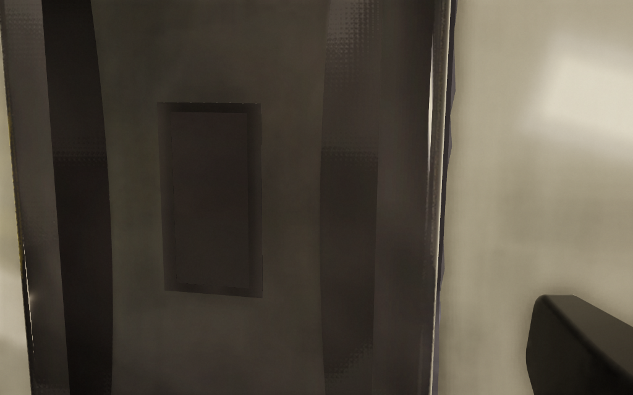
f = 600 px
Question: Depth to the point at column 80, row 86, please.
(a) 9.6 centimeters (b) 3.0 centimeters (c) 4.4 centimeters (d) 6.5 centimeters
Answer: d

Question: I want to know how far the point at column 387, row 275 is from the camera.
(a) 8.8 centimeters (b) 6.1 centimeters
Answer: b

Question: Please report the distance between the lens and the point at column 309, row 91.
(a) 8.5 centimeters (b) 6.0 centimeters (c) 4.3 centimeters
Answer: b

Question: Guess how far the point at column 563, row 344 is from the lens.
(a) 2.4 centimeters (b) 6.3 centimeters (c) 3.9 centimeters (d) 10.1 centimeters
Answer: b

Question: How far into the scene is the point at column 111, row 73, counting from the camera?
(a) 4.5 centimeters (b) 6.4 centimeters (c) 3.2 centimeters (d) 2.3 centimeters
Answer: b

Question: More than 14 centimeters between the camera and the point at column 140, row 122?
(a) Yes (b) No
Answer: b

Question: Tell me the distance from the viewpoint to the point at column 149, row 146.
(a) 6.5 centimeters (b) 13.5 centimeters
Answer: a

